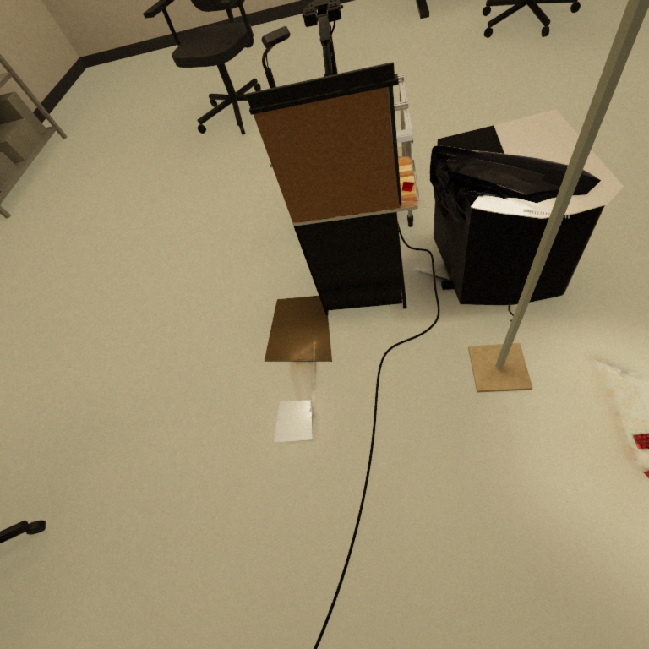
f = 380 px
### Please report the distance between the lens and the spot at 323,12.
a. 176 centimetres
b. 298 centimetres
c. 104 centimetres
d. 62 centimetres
c

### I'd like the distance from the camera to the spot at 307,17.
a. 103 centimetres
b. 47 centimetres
a

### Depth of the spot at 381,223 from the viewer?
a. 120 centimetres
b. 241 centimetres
a

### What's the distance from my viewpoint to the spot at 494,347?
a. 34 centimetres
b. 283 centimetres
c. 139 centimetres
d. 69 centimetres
c

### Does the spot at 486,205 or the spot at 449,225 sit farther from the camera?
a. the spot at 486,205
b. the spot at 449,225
b

